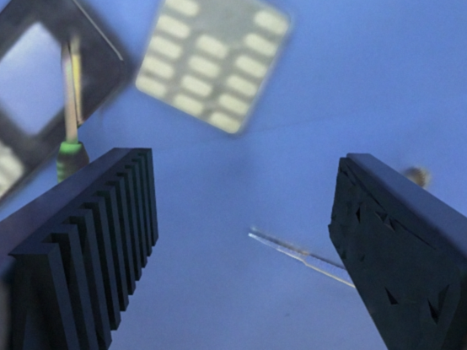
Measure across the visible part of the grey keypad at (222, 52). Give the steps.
Physical span ≈ 4.3 cm
Edge pixels: (157, 21), (265, 73)
Apparent span = √((265 - 157)² + (73 - 21)²) = 120 px
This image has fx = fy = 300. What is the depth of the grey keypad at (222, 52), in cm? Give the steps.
Distance from the camera = focal length · physical span / apparent span = 300 · 4.3 / 120 = 10.8 cm
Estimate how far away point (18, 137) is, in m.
0.12
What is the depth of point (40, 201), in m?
0.04
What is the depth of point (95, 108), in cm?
11.6
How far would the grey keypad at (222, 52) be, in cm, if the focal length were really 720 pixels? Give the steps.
Distance from the camera = focal length · physical span / apparent span = 720 · 4.3 / 120 = 25.8 cm
